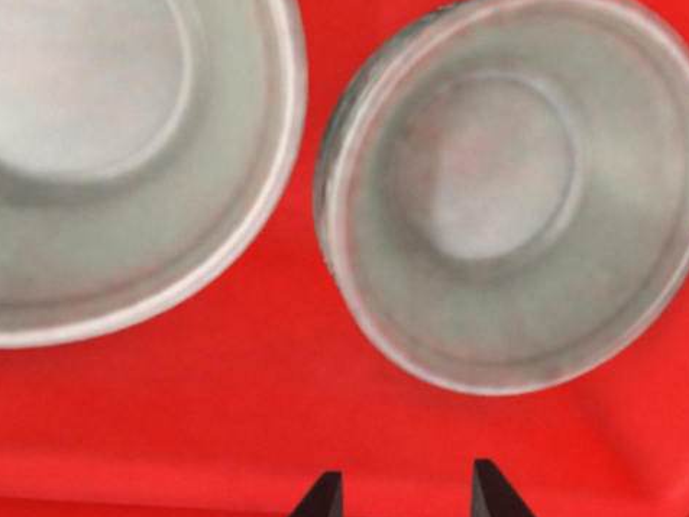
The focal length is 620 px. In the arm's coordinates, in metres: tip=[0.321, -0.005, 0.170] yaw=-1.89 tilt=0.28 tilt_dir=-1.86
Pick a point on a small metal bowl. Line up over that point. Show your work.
Small metal bowl: at (508, 216)
Going straight down, the gripper lands at: (294, 184)
Gap right in the picture ≈ 0.087 m
Gap up in the picture ≈ -0.009 m
Picture right, in the arm's axes = (cos(yaw), sin(yaw)) = (cos(-1.89), sin(-1.89)) = (-0.314, -0.949)
Picture up, in the arm's axes = (-sin(yaw), cos(yaw)) = (0.949, -0.314)
Move = gap right × picture right + gap up × picture up = 0.087 × (-0.314, -0.949) + (-0.009) × (0.949, -0.314) = (-0.036, -0.080) m
Target = tip + move = (0.321, -0.005) + (-0.036, -0.080) = (0.285, -0.085) m
Length of the move = √((-0.036)² + (-0.080)²) = 0.088 m
Lined up already (within 0.02 m)? 0.088 ≥ 0.02, so no
